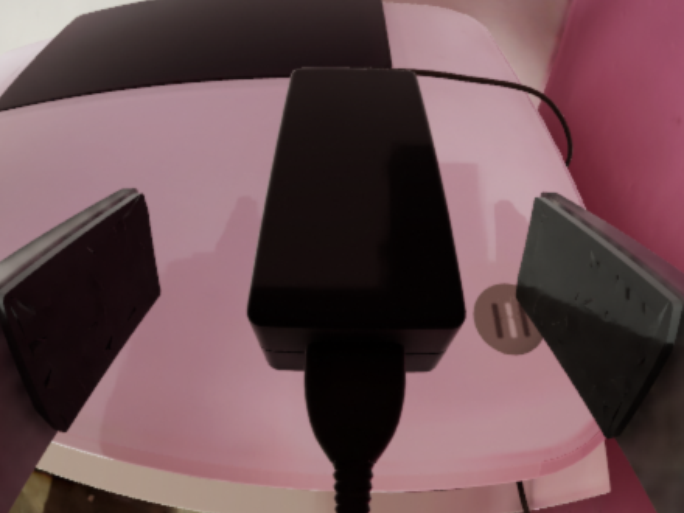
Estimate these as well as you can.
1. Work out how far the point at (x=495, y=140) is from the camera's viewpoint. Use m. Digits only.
0.154
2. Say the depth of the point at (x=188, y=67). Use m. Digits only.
0.186
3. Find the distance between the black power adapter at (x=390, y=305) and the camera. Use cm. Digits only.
7.7
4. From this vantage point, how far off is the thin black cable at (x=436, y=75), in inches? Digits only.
6.5
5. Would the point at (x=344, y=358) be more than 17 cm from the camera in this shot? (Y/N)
N.
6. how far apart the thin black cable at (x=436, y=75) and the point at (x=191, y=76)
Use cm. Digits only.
12.0
